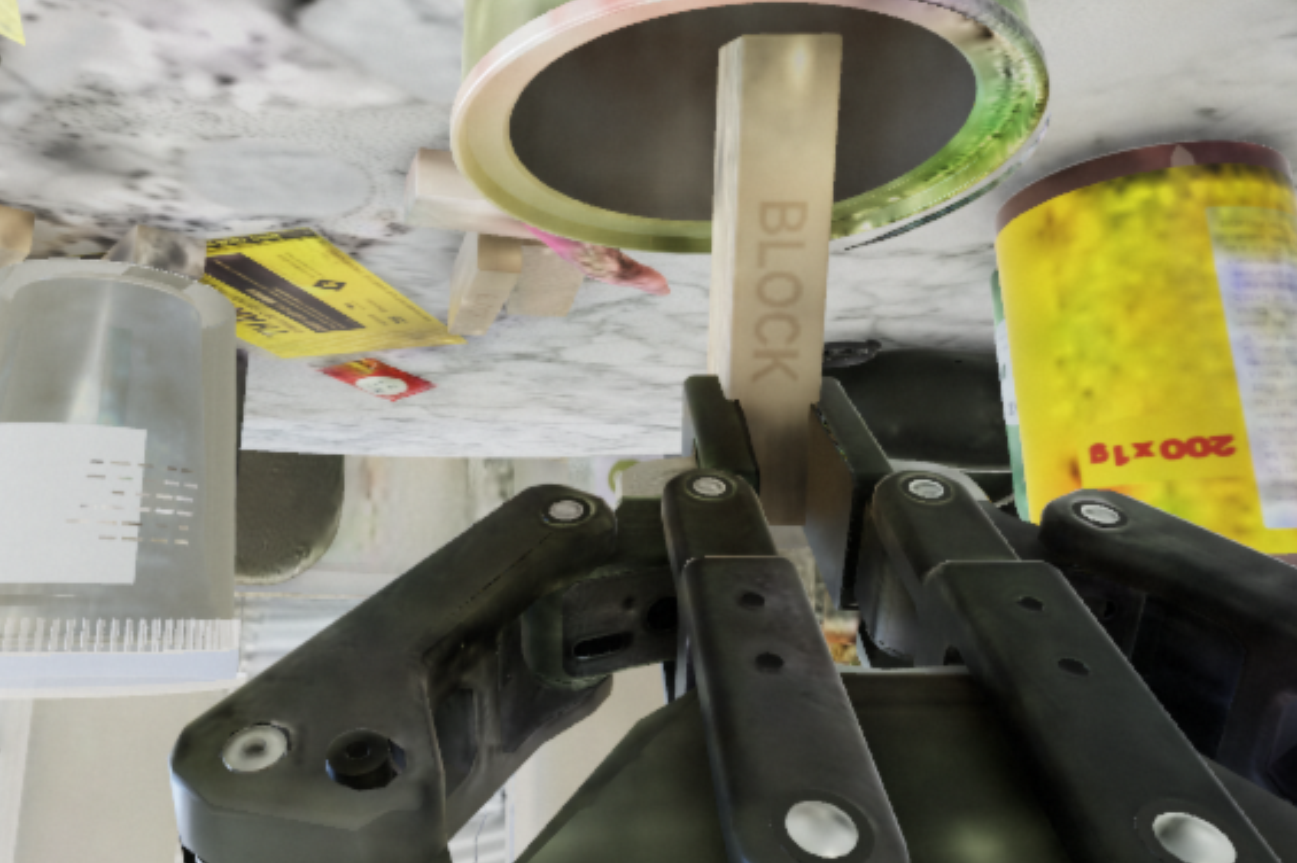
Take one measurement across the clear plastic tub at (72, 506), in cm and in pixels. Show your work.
True span ≈ 13.9 cm
Opposite edges: (48, 259), (57, 697)
Span in pixels = sqrt((57 - 48)^2 + (697 - 259)^2) = 438 px
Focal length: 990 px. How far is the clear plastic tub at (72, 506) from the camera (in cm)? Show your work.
Depth = focal length * true span / span in pixels = 990 * 13.9 / 438 = 31.4 cm
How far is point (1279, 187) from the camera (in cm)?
27.2
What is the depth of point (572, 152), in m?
0.190
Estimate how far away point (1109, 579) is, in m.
0.111
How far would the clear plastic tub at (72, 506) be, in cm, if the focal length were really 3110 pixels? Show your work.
Depth = focal length * true span / span in pixels = 3110 * 13.9 / 438 = 98.7 cm
